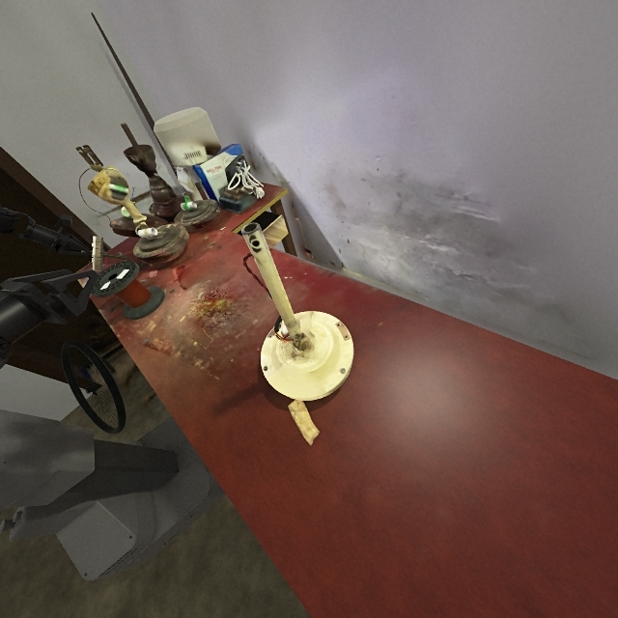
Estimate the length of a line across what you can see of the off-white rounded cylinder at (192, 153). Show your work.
Real span ≈ 24.0 cm
Edge pixels: (173, 165), (218, 138)
Span in pixels = √((218 − 173)² + (165 − 138)²) = 52 px
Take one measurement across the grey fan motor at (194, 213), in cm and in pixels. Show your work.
Real span ≈ 16.5 cm
Edge pixels: (181, 209), (214, 220)
Span in pixels = √((214 − 181)² + (220 − 209)²) = 35 px
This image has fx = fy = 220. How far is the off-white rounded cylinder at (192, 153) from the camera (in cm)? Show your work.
Distance = focal length × real span / span in pixels = 220 × 24.0 / 52 = 101.5 cm
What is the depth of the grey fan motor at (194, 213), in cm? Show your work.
Distance = focal length × real span / span in pixels = 220 × 16.5 / 35 = 103.7 cm
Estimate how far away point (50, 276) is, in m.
0.42
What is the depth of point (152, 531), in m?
0.99
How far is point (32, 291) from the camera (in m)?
0.36
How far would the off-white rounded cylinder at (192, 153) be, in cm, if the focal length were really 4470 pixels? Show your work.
Distance = focal length × real span / span in pixels = 4470 × 24.0 / 52 = 2063.1 cm
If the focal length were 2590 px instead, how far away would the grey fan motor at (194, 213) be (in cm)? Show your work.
Distance = focal length × real span / span in pixels = 2590 × 16.5 / 35 = 1221.0 cm
